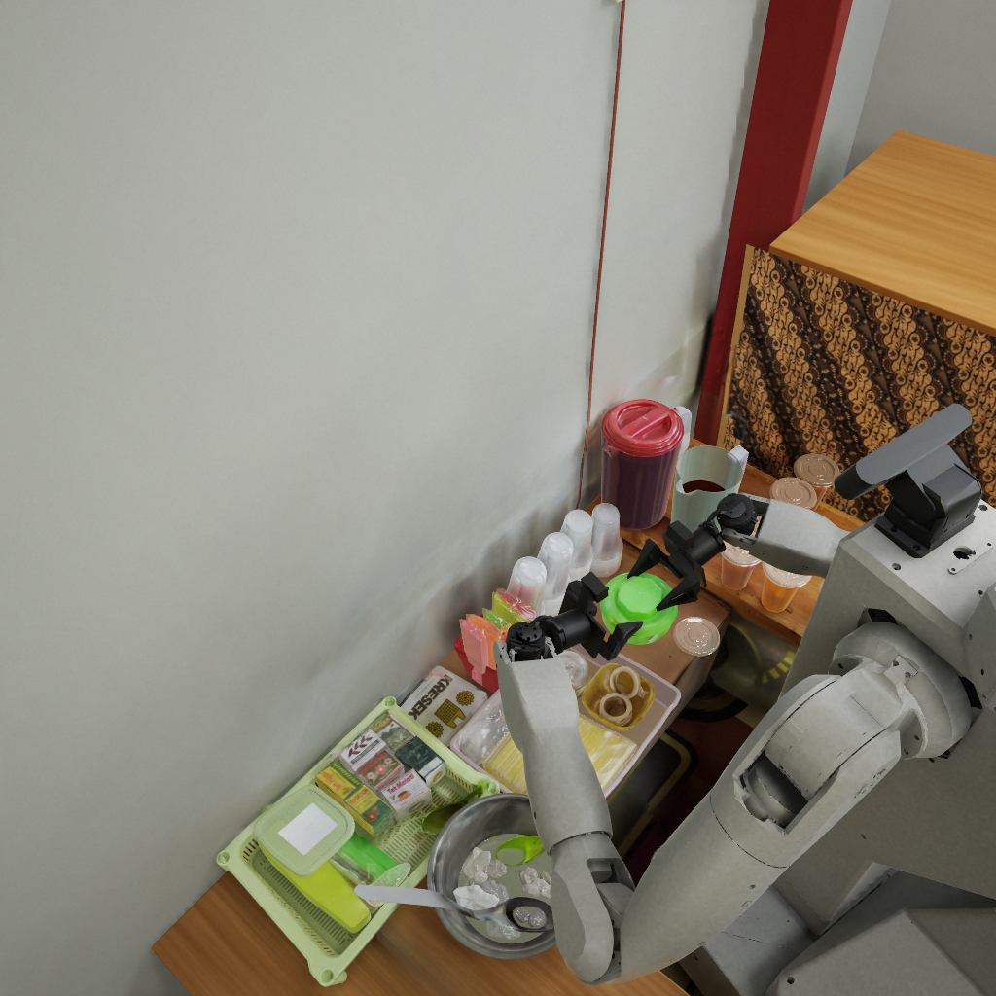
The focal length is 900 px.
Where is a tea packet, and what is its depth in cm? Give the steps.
Position in the image: (370, 802)
Endpoints: (352, 793), (386, 827)
Size in pixels = sqrt((386 - 352)^2 + (827 - 793)^2) = 48 px
True size: about 8.7 cm
Distance = focal length * true size / size in pixels = 900 * 8.7 / 48 = 163.1 cm
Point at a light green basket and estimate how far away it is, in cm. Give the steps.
Position in the image: (320, 961)
Endpoints: (225, 848), (364, 947)
Size in pixels = sqrt((364 - 225)^2 + (947 - 848)^2) = 171 px
True size: about 29.3 cm
Distance = focal length * true size / size in pixels = 900 * 29.3 / 171 = 154.2 cm
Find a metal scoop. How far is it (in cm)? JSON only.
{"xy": [414, 896], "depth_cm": 141.8}
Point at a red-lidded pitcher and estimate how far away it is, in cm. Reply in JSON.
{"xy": [626, 486], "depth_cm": 188.9}
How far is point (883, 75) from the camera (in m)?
2.189
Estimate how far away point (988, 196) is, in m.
1.836
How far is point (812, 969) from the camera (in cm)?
134.4
